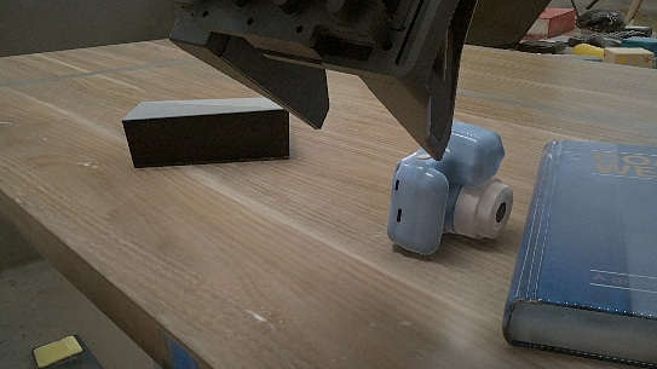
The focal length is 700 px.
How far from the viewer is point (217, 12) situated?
0.749 feet

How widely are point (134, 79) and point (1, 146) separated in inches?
11.31

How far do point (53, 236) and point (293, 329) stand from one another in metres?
0.18

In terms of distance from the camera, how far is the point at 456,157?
37.0cm

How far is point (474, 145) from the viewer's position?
0.36 metres

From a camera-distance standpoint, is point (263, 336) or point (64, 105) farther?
point (64, 105)

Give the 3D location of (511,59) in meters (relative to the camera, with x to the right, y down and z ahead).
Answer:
(0.243, -0.166, 0.935)

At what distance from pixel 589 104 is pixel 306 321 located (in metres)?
0.48

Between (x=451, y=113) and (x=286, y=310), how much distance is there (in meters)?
0.12

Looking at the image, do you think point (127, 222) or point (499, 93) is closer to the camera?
point (127, 222)

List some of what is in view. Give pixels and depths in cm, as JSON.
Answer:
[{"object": "black rectangular block", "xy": [155, 133], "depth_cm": 51.3}]

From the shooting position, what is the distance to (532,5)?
1.34 metres

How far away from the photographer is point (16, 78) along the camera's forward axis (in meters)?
0.87

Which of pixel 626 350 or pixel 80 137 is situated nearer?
pixel 626 350

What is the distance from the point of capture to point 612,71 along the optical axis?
84.4 centimetres

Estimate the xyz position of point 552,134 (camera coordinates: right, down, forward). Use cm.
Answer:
(18.7, -4.1, 58.8)

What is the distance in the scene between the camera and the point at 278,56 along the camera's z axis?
0.23 m

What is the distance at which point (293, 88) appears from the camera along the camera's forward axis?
293mm
